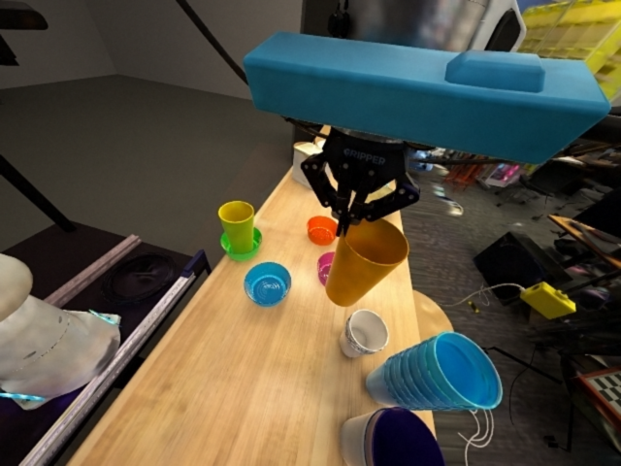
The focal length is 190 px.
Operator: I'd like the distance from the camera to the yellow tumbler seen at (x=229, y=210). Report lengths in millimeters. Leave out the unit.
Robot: 517
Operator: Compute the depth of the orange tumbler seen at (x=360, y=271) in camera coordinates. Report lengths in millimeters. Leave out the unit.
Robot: 228
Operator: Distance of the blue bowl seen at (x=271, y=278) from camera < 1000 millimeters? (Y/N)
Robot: Y
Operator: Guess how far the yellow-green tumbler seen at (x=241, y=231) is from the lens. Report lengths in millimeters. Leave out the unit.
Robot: 487
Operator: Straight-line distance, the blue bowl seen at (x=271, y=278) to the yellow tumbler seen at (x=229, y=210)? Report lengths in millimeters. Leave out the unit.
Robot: 225
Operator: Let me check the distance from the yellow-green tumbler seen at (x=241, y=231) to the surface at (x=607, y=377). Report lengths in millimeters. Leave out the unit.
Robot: 1992
